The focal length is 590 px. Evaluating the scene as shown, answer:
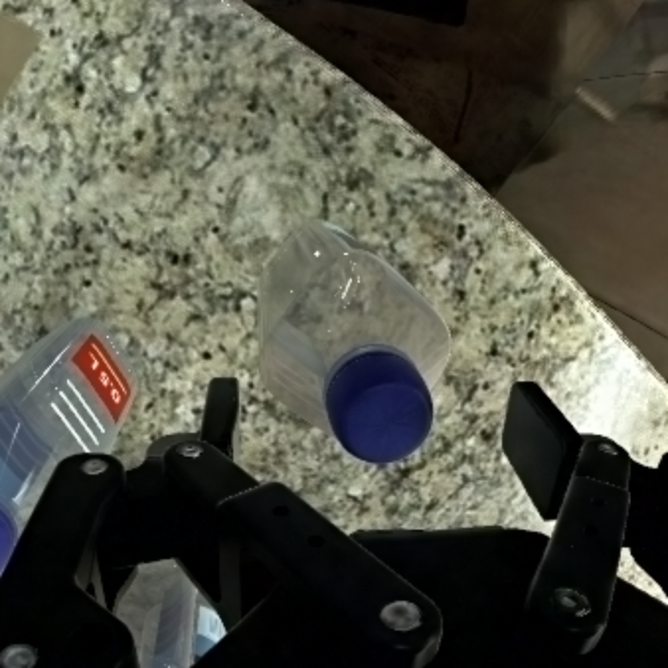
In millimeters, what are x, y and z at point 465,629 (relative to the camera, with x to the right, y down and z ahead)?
(19, 41, 75)

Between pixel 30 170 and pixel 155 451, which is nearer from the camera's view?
pixel 155 451

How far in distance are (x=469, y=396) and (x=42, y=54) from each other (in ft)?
1.069

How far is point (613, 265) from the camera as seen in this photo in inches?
25.57

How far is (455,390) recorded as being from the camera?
1.207ft

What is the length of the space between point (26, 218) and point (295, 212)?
0.502 feet

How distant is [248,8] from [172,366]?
209 mm

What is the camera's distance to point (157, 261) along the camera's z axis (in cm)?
32.0

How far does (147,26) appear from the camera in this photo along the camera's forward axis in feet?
0.915

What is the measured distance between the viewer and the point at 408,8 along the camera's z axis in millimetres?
981

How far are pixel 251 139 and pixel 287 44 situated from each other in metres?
0.056

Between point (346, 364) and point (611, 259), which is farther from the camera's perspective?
point (611, 259)

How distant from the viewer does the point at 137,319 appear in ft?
1.078

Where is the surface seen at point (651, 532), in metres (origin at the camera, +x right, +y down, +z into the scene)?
(0.074, 0.044, 0.119)

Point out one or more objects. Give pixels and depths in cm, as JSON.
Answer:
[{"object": "blue capped bottle", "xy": [342, 297], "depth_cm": 19.4}]

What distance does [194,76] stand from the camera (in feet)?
0.956

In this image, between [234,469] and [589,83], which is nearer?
[234,469]

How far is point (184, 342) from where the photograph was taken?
1.105 feet
